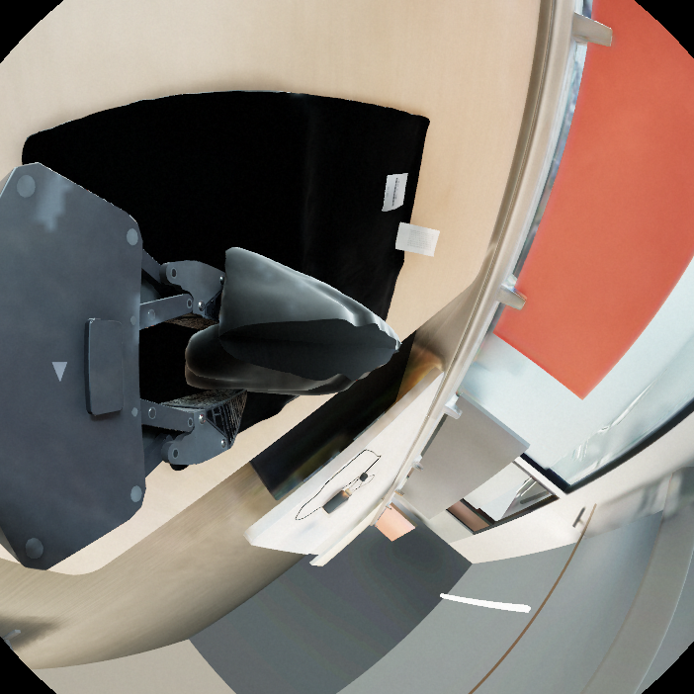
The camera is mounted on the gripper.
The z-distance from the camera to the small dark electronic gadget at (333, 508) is 808 mm.
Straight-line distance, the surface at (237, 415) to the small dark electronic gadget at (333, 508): 771 mm.
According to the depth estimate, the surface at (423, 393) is 856 mm from the camera.
